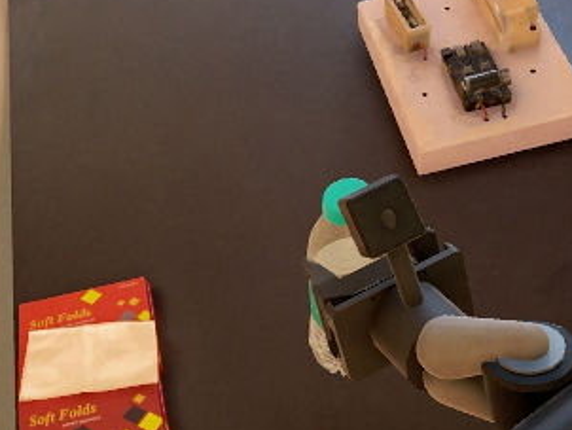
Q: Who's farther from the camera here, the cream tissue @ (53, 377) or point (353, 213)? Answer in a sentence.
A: My answer is the cream tissue @ (53, 377).
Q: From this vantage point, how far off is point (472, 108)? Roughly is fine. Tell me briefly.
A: 40 in, roughly.
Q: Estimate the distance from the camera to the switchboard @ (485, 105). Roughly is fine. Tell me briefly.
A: 40 in, roughly.
